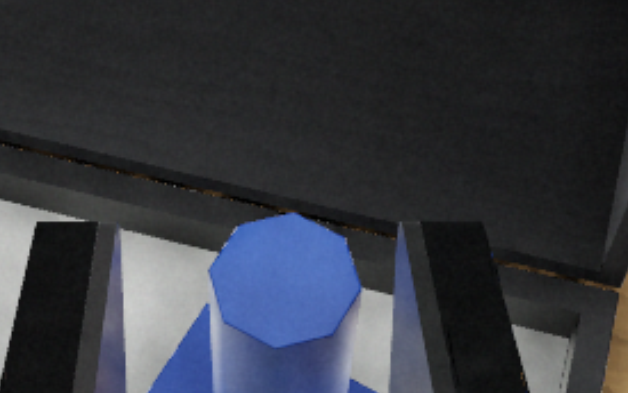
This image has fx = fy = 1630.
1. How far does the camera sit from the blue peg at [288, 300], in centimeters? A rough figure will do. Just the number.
15
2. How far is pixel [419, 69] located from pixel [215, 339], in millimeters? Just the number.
60
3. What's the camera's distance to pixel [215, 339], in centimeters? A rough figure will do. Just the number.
16
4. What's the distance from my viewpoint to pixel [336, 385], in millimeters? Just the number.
160
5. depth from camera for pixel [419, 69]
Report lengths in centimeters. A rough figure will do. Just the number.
20
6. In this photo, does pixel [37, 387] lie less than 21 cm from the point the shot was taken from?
Yes
